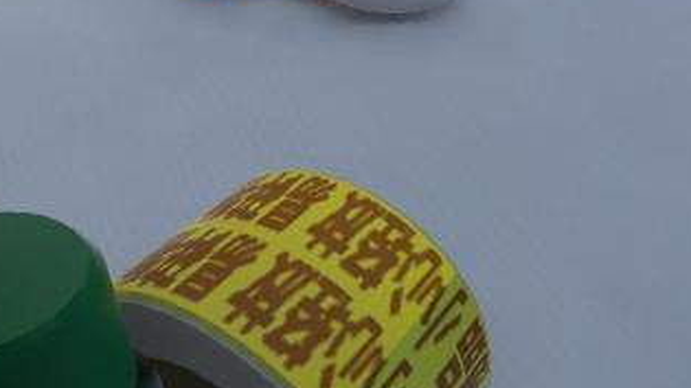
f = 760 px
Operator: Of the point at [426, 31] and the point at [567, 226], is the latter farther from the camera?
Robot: No
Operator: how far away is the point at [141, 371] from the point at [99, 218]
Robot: 0.146 metres
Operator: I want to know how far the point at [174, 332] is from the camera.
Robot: 0.137 metres
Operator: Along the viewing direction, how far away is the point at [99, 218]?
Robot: 0.277 metres
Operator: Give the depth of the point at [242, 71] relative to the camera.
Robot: 0.360 metres
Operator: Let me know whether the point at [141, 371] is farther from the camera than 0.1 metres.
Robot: Yes
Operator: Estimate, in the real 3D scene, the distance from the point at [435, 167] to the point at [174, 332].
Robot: 0.180 metres
